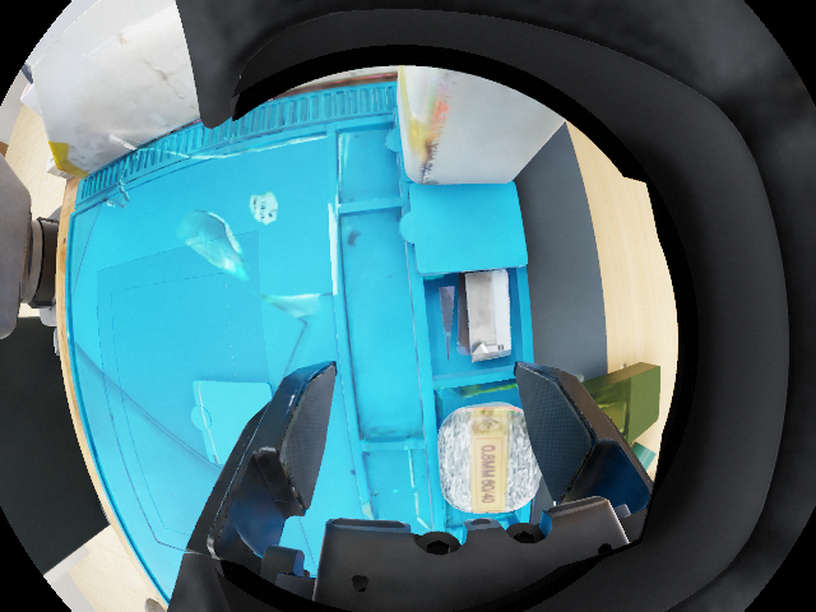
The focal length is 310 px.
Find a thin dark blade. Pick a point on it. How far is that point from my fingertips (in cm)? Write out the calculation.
Where the fingertips would meet: pixel (427, 368), depth ≈ 11.0 cm
Thin dark blade: pixel (449, 295), depth ≈ 13.3 cm
Ahead = object depth - fingertip depth = 13.3 - 11.0 = 2.3 cm
Right of the fingertips ≈ 1.1 cm
Down from the fingertips ≈ -2.7 cm
Straight-line distance = √(ahead² + right² + down²) = √(2.3² + 1.1² + (-2.7)²) = 3.7 cm
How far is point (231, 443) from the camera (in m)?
0.133
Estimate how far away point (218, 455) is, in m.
0.133
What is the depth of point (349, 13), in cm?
1.2
